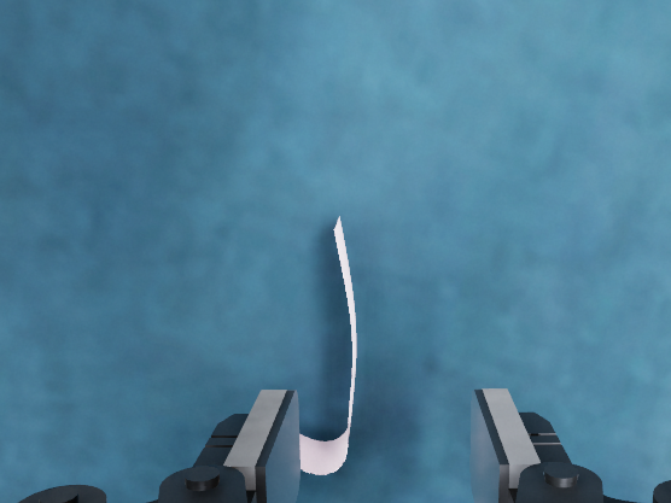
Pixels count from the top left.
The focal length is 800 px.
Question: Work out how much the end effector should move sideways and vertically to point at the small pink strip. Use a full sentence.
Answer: Getting the TCP in line with the small pink strip takes 18 millimeters left and 22 millimeters down.

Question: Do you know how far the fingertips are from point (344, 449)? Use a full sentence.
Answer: Point (344, 449) is located 45 millimeters from the end effector's fingertips.

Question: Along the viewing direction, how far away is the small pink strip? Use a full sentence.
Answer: The small pink strip is at a depth of 204 millimeters.

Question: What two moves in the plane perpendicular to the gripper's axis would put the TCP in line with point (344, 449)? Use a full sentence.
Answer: The in-plane displacement from the gripper axis to point (344, 449) amounts to 11 millimeters left and 19 millimeters down.

